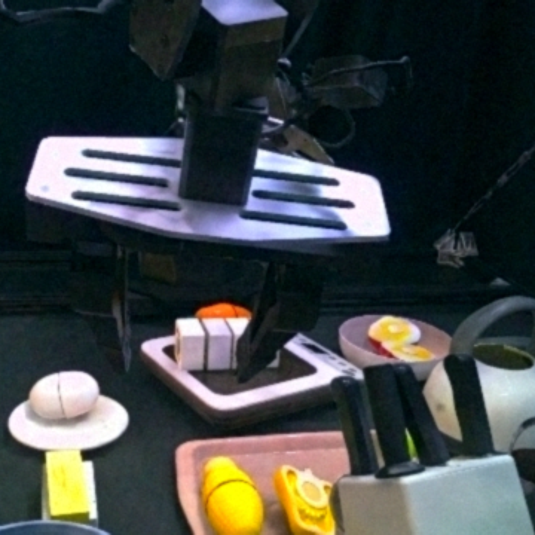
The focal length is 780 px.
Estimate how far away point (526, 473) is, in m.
0.610
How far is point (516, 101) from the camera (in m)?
1.043
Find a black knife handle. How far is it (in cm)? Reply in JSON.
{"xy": [473, 413], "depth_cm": 40.9}
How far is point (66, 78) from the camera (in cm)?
102.4
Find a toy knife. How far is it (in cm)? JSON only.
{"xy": [349, 410], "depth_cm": 42.3}
